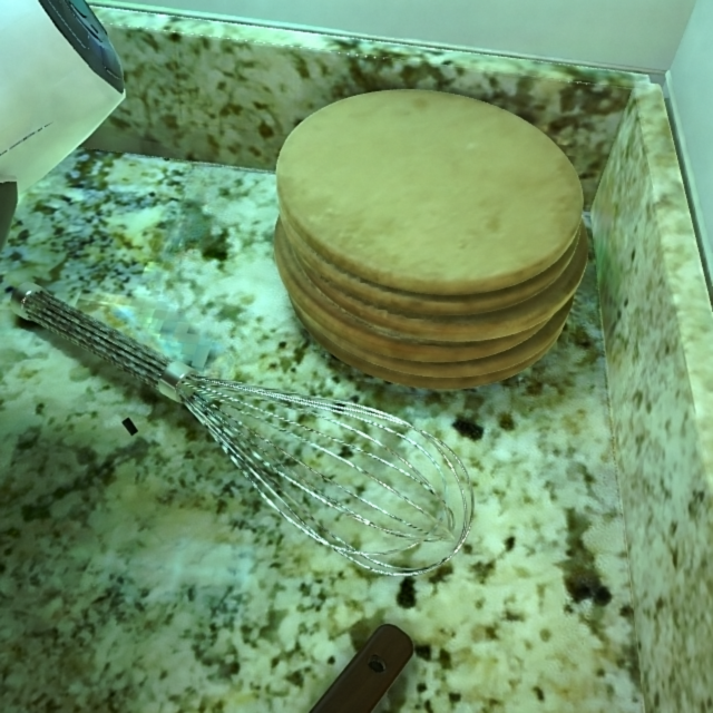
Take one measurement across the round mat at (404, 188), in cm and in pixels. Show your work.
Actual size ≈ 17.3 cm
Edges: (276, 173), (582, 211)
Size in the image = √((582 − 276)² + (211 − 173)²) = 308 px
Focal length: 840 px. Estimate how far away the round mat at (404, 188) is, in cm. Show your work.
Depth = focal length × actual size ÷ size in the image = 840 × 17.3 ÷ 308 = 47.2 cm
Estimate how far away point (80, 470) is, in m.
0.440
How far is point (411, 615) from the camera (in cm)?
40.2
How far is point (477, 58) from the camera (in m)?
0.542
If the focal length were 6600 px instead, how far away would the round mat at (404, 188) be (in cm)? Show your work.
Depth = focal length × actual size ÷ size in the image = 6600 × 17.3 ÷ 308 = 370.7 cm
